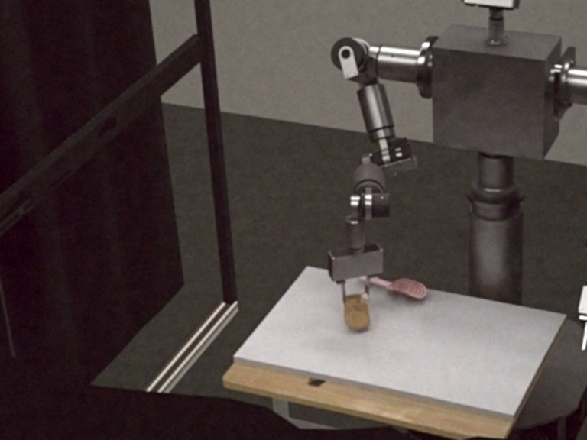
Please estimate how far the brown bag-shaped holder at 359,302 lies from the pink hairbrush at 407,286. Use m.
Best guess: 0.18 m.
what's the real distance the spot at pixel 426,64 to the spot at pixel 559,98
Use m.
~0.38 m
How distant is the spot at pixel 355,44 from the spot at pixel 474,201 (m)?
Around 0.56 m, point to point.
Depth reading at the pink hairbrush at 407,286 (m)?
Maybe 4.56 m.
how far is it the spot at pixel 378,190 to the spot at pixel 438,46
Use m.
~0.42 m
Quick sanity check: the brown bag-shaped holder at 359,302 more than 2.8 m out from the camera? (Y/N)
Y
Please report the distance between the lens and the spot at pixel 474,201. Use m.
Approximately 4.46 m.
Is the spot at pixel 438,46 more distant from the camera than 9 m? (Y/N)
N
